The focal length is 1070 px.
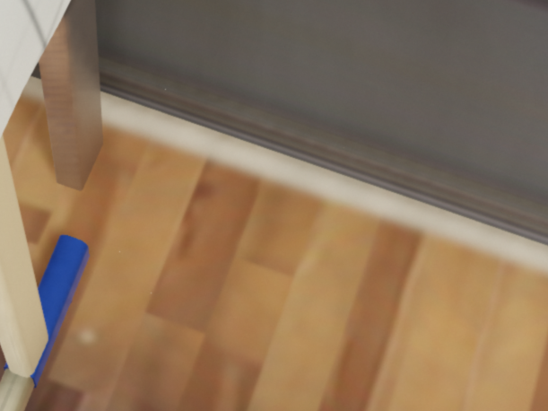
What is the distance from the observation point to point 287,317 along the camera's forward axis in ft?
3.551

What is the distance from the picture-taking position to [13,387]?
95.8 centimetres

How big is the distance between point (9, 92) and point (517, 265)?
872mm

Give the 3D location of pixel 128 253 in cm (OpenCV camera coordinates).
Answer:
(-15.0, 4.9, 109.2)

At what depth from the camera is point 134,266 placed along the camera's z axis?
1087 mm

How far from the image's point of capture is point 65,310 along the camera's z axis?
1.023 meters

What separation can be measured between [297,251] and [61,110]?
0.959ft

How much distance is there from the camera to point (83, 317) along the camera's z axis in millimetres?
1055

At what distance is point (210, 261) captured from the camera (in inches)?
43.27

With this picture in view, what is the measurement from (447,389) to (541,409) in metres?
0.093

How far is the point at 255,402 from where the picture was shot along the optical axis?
1.038 meters

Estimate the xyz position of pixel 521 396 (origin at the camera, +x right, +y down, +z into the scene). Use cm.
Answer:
(24.4, 18.9, 107.5)

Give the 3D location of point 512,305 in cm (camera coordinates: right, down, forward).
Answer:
(24.3, 10.3, 111.8)

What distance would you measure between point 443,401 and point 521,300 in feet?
0.464

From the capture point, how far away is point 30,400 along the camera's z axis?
3.317 feet

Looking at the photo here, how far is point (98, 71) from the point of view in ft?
3.335
